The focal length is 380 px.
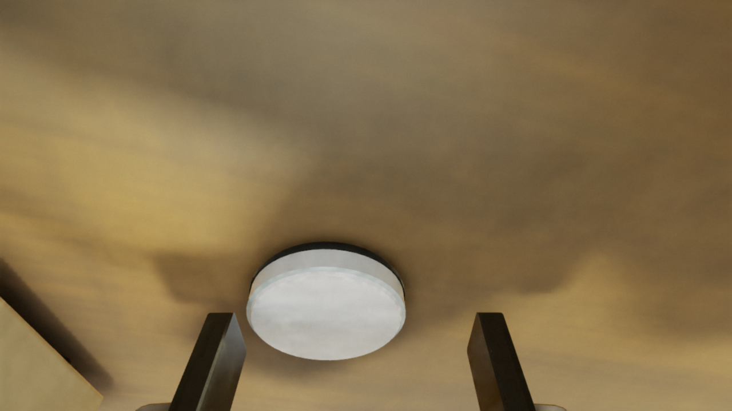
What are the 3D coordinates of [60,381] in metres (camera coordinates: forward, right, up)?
(0.152, -0.123, -0.071)

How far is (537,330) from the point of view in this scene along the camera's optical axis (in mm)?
167

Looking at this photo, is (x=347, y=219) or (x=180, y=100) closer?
(x=180, y=100)

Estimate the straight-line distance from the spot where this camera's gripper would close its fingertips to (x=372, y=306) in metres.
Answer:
0.006

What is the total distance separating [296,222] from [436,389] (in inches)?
5.39

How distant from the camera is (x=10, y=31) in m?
0.083

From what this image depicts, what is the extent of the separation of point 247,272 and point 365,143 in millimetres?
68

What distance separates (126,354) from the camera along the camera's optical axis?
0.171 m

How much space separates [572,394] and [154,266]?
0.729ft

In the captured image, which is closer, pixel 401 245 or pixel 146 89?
pixel 146 89

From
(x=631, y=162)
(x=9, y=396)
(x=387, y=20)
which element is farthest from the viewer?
(x=9, y=396)

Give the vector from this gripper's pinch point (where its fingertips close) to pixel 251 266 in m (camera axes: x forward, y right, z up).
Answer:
(0.003, -0.038, 0.013)

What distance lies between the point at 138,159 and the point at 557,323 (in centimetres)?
17.0

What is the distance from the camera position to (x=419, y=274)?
140mm

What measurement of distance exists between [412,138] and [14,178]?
11.4cm

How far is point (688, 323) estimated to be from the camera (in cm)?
16.6

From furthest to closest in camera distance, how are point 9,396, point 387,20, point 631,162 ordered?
point 9,396 → point 631,162 → point 387,20

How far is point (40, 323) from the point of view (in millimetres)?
154

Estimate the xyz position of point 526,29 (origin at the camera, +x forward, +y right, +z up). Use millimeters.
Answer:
(85, 36, 40)

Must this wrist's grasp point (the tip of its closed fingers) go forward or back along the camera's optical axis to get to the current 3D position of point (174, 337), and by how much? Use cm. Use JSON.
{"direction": "forward", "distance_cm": 3.1}

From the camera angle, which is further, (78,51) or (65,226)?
(65,226)

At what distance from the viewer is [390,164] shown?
108mm

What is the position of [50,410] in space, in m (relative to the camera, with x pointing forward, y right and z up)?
(0.147, -0.123, -0.080)

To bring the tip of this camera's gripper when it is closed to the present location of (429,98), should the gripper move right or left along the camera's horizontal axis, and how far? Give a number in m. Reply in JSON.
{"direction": "right", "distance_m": 0.019}

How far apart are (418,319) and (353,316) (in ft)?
0.129

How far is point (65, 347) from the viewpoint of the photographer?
0.544ft

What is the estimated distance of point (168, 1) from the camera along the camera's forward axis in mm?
80
